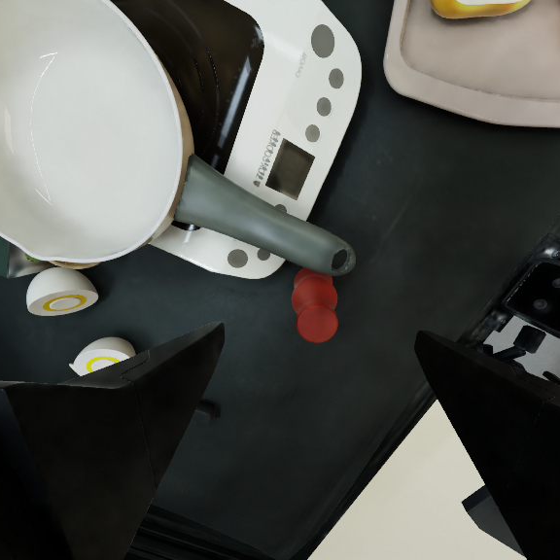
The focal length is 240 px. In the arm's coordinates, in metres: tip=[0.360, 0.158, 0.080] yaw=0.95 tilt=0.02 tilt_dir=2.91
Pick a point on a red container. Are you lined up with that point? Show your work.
Red container: pixel (317, 297)
Going straight down, the gripper lands at: (318, 326)
Gap right in the picture ≈ -0.001 m
Gap up in the picture ≈ 0.009 m
Picture right, in the arm's axes = (cos(yaw), sin(yaw)) = (cos(0.95), sin(0.95)) = (0.582, 0.813)
Picture up, in the arm's axes = (-sin(yaw), cos(yaw)) = (-0.813, 0.582)
Move = gap right * picture right + gap up * picture up = -0.001 * (0.582, 0.813) + 0.009 * (-0.813, 0.582) = (-0.008, 0.004) m
Goal = tip + move = (0.360, 0.158) + (-0.008, 0.004) = (0.352, 0.162) m
Length of the move = sqrt((-0.008)^2 + 0.004^2) = 0.009 m
Lined up (within 0.02 m)? 0.009 < 0.02, so yes
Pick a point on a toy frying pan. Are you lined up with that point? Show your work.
Toy frying pan: pixel (89, 177)
Going straight down, the gripper lands at: (318, 326)
Gap right in the picture ≈ -0.135 m
Gap up in the picture ≈ 0.068 m
Picture right, in the arm's axes = (cos(yaw), sin(yaw)) = (cos(0.95), sin(0.95)) = (0.582, 0.813)
Picture up, in the arm's axes = (-sin(yaw), cos(yaw)) = (-0.813, 0.582)
Move = gap right * picture right + gap up * picture up = -0.135 * (0.582, 0.813) + 0.068 * (-0.813, 0.582) = (-0.134, -0.070) m
Goal = tip + move = (0.360, 0.158) + (-0.134, -0.070) = (0.226, 0.088) m
Length of the move = sqrt((-0.134)^2 + (-0.070)^2) = 0.151 m
Lined up (within 0.02 m)? 0.151 >= 0.02, so no
